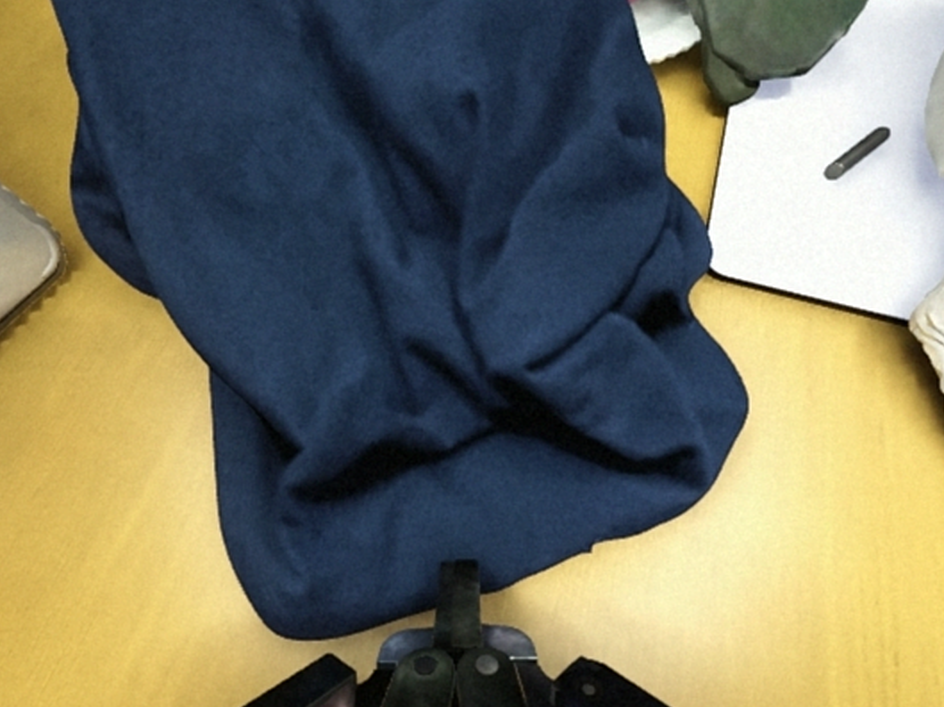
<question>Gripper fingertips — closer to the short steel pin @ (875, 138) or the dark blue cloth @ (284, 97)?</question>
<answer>the dark blue cloth</answer>
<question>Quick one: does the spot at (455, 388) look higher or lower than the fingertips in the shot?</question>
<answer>higher</answer>
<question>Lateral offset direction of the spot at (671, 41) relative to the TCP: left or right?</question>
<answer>right</answer>
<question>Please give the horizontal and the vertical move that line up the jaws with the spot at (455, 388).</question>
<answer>left: 0 centimetres; up: 6 centimetres</answer>
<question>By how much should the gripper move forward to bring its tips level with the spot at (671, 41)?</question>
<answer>11 centimetres</answer>
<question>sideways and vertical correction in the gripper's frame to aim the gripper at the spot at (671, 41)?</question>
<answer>right: 10 centimetres; up: 21 centimetres</answer>
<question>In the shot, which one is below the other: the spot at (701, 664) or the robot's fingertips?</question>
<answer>the spot at (701, 664)</answer>
